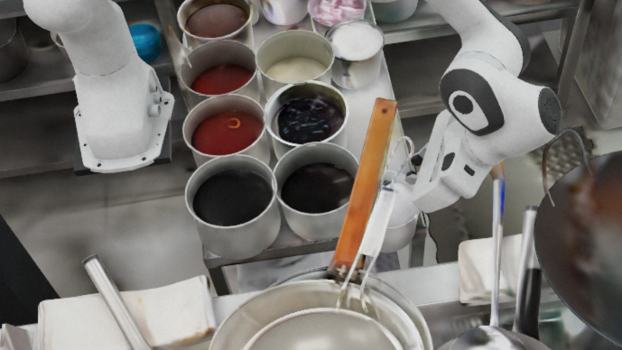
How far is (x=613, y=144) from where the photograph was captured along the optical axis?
95.39 inches

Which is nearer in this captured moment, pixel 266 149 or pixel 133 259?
pixel 266 149

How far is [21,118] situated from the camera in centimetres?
237.0

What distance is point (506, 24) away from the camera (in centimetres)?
117.3

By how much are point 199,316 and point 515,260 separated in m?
0.53

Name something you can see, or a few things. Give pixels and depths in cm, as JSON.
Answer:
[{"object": "white folded towel", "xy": [71, 318], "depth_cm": 127.5}]

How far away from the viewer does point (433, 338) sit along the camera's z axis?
130.4 centimetres

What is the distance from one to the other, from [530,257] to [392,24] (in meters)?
1.00

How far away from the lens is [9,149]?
2296 millimetres

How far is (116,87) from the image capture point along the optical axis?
1.33 metres

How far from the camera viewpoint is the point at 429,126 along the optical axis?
8.288ft

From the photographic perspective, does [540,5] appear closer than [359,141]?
No

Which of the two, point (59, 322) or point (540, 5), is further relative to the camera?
point (540, 5)

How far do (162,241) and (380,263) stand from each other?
29.57 inches

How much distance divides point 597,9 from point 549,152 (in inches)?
17.76

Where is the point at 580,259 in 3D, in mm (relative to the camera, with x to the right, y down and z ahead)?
(431, 135, 1236)

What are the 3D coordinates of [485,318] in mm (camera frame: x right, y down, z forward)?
(297, 245, 1318)

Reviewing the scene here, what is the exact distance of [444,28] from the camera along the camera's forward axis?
2.04m
